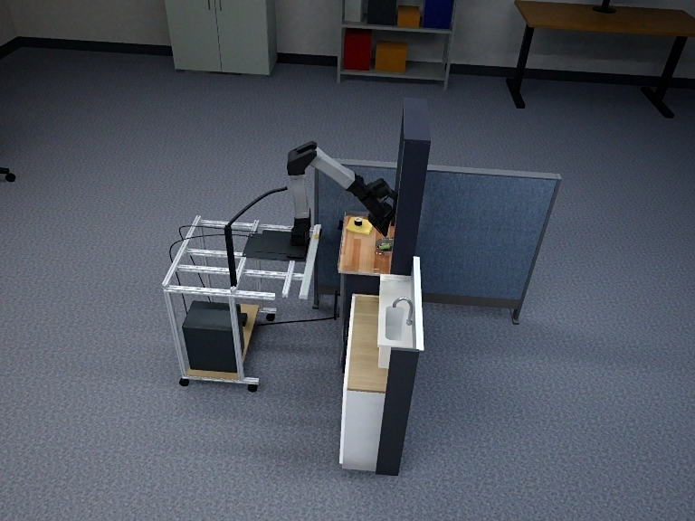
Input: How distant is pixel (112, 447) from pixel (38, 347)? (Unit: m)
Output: My estimate is 0.72 m.
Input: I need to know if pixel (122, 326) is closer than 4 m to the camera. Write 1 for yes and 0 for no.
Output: 1
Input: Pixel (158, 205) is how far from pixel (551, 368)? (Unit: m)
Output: They're about 2.49 m apart.
